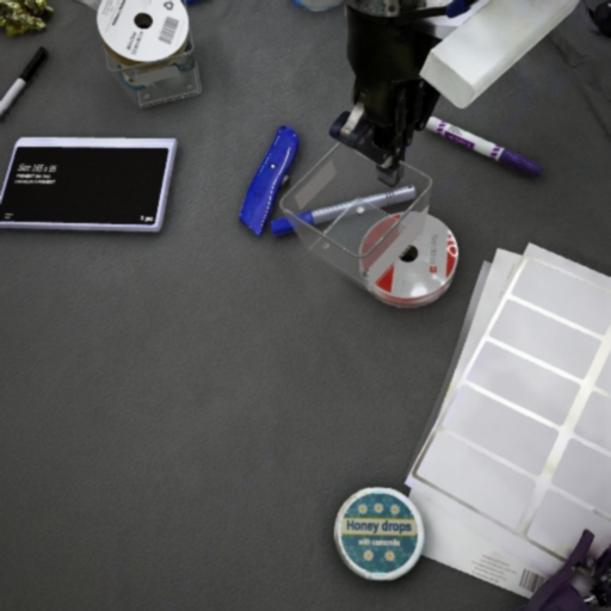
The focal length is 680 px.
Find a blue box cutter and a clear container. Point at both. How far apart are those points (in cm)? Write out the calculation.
Blue box cutter: at (251, 213), depth: about 74.2 cm
Clear container: at (146, 76), depth: about 77.1 cm
Gap in the image plane: about 19.9 cm
Depth gap = 77.1 - 74.2 = 2.9 cm
Total distance = sqrt(gap in the image plane^2 + depth gap^2) = sqrt(19.9^2 + 2.9^2) = 20.1 cm
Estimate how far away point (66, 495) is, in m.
0.652
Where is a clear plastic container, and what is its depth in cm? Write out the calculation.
Position in the image: (371, 244)
Opposite edges: (315, 164), (408, 249)
Size in the image = sqrt((408 - 315)^2 + (249 - 164)^2) = 126 px
Physical size: about 11.4 cm
Depth = focal length * physical size / size in the image = 680 * 11.4 / 126 = 61.5 cm
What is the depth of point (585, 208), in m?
0.712
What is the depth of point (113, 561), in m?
0.624
